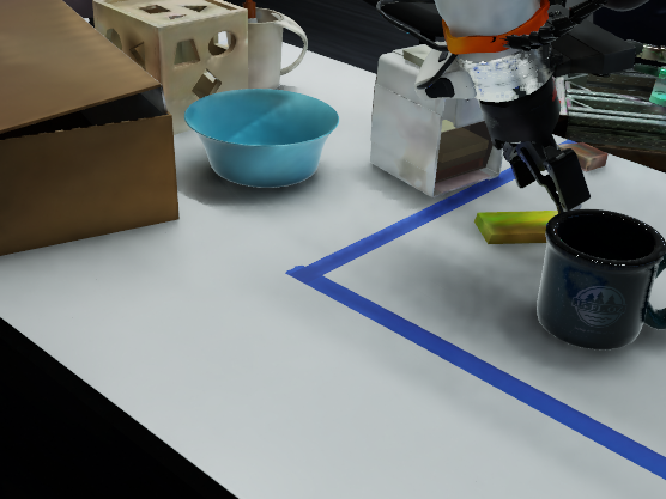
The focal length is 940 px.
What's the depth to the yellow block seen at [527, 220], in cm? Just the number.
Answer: 101.7
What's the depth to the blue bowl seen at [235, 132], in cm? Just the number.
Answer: 117.5
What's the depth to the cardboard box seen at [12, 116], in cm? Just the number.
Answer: 89.9
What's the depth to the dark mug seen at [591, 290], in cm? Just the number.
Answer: 80.1
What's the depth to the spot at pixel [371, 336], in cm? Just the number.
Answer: 83.7
